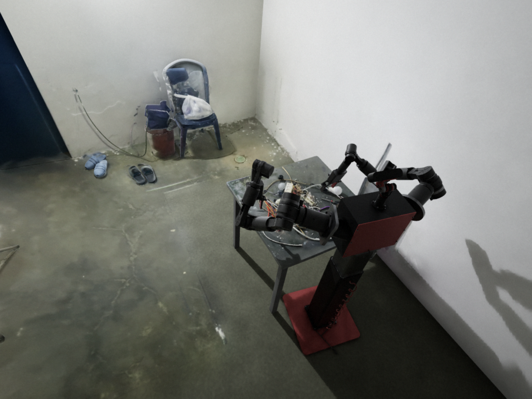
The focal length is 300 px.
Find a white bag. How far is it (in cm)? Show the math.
Location: (189, 109)
Opposite edges: (192, 119), (194, 96)
Size in the image = sqrt((194 - 192)^2 + (119 - 96)^2) = 23 px
Real size ≈ 23.4 cm
Distance from the camera = focal length * real size / size in the image = 300 * 23.4 / 23 = 305.2 cm
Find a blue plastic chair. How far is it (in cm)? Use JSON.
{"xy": [211, 120], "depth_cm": 333.3}
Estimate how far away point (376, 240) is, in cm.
149.5
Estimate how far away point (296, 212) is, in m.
1.371
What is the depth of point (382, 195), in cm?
135.7
